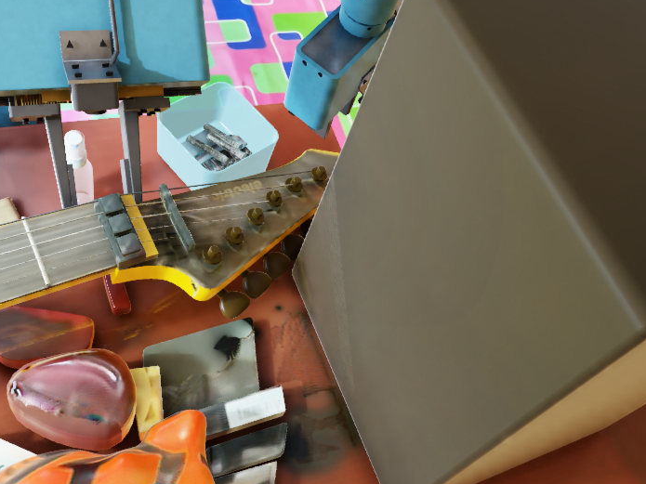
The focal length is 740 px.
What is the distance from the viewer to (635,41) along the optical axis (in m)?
0.296

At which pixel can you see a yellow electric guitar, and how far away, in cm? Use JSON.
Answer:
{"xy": [183, 230], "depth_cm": 41.1}

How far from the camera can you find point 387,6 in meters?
0.604

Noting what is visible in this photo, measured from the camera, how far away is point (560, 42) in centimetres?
28.4

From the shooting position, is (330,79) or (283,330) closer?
(283,330)

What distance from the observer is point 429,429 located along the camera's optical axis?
0.355m

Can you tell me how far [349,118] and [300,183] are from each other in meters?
1.671

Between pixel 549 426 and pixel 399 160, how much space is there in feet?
0.447

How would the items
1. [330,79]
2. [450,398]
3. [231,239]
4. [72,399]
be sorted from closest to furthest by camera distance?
[450,398], [72,399], [231,239], [330,79]

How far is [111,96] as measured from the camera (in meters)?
0.399

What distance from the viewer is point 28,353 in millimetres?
406

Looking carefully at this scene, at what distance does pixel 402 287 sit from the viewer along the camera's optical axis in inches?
13.83

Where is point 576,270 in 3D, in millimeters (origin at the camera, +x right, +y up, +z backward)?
(83, -9, -242)

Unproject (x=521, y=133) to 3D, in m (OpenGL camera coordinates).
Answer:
(0.068, 0.037, -0.255)

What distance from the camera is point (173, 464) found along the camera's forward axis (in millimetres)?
373

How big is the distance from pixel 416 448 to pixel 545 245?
0.520ft

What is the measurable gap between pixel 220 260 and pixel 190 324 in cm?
5.8

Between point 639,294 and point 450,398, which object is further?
point 450,398
